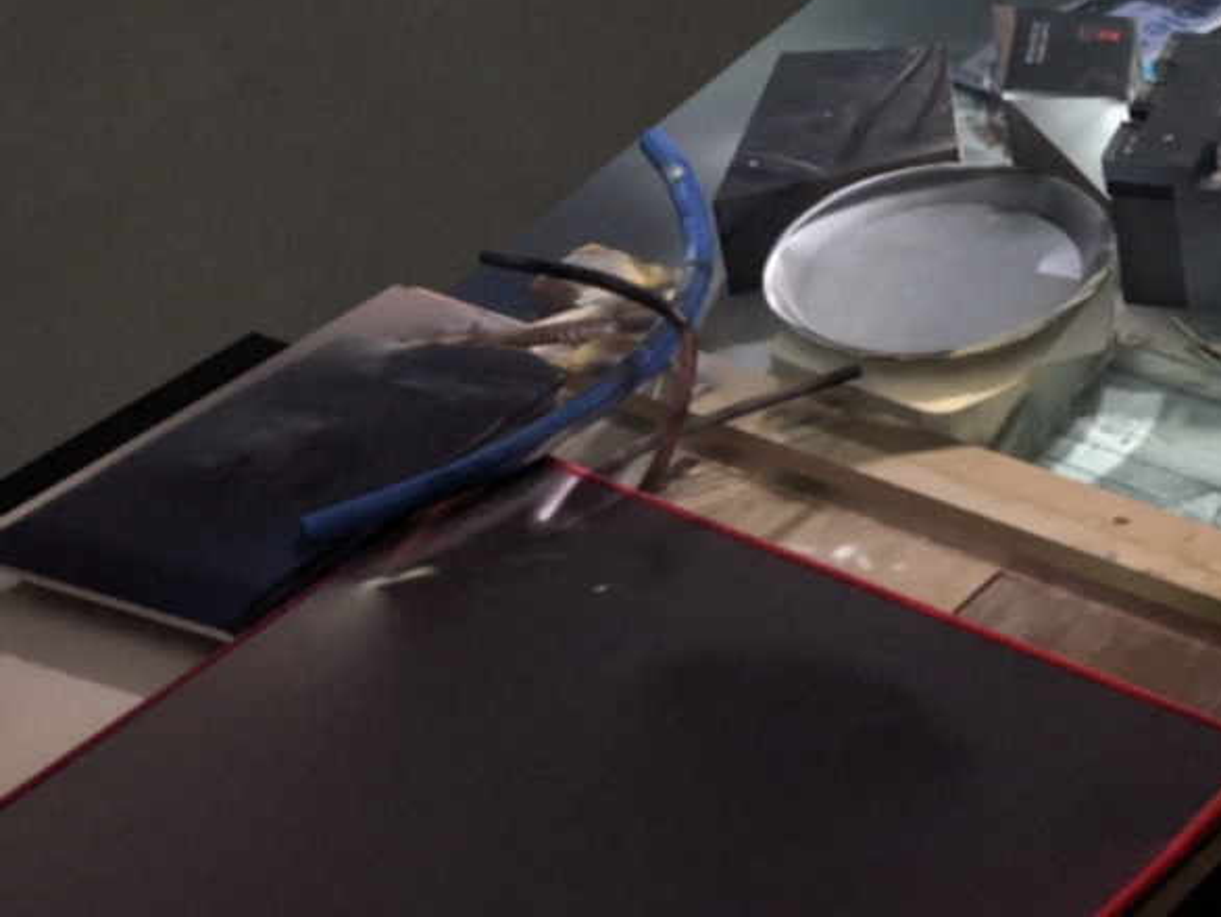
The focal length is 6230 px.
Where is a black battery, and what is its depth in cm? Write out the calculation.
Location: (1180, 228)
Endpoints: (1206, 312), (1212, 33)
Size in pixels = sqrt((1212 - 1206)^2 + (312 - 33)^2) = 279 px
Actual size ≈ 13.9 cm
Distance from the camera = focal length * actual size / size in pixels = 6230 * 13.9 / 279 = 310.4 cm
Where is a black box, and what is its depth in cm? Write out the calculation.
Location: (811, 149)
Endpoints: (723, 180), (960, 140)
Size in pixels = sqrt((960 - 723)^2 + (180 - 140)^2) = 240 px
Actual size ≈ 11.4 cm
Distance from the camera = focal length * actual size / size in pixels = 6230 * 11.4 / 240 = 295.9 cm
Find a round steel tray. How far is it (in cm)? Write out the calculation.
Location: (997, 276)
Endpoints: (762, 289), (1112, 239)
Size in pixels = sqrt((1112 - 762)^2 + (289 - 239)^2) = 354 px
Actual size ≈ 16.4 cm
Distance from the camera = focal length * actual size / size in pixels = 6230 * 16.4 / 354 = 288.6 cm
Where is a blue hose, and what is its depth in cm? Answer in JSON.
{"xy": [444, 478], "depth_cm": 277.3}
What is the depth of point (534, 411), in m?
2.844
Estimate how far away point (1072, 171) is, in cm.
296.8
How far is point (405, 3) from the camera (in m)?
3.813
